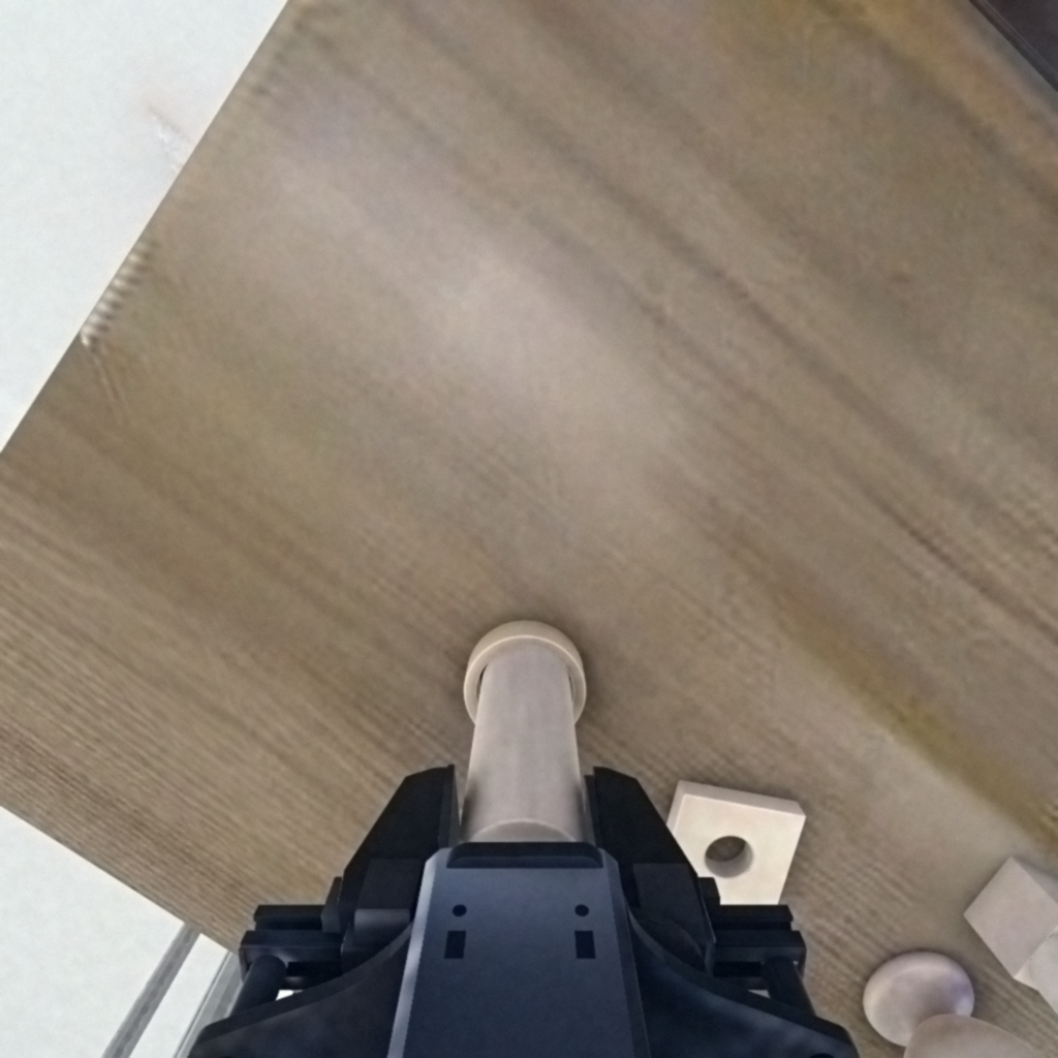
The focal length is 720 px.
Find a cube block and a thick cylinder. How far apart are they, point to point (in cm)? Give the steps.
Cube block: pixel (1021, 927), depth ≈ 25.3 cm
Thick cylinder: pixel (521, 709), depth ≈ 19.2 cm
Difference across the image ≈ 19.9 cm
Depth difference = 25.3 - 19.2 = 6.1 cm
Straight-line distance = √(difference across the image² + depth difference²) = √(19.9² + 6.1²) = 20.8 cm
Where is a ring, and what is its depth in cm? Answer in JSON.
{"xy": [572, 663], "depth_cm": 23.6}
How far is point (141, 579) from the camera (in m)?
0.245
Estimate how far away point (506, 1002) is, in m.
0.080
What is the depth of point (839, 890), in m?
0.273
